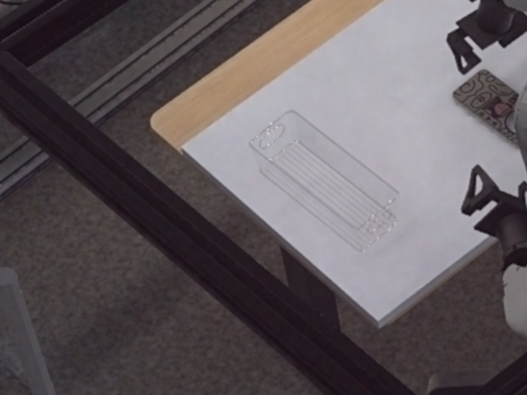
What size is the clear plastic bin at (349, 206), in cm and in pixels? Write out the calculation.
Real size ≈ 27.2 cm
Opposite edges: (263, 129), (389, 230)
Apparent size = √((389 - 263)² + (230 - 129)²) = 161 px
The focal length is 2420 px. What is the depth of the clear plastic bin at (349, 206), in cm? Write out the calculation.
Distance from the camera = focal length · real size / apparent size = 2420 · 27.2 / 161 = 408.8 cm
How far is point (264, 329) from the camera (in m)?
2.132
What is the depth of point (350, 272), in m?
3.822
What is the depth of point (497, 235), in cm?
354.2
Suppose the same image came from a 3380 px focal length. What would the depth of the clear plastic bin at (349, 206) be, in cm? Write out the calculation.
Distance from the camera = focal length · real size / apparent size = 3380 · 27.2 / 161 = 571.0 cm
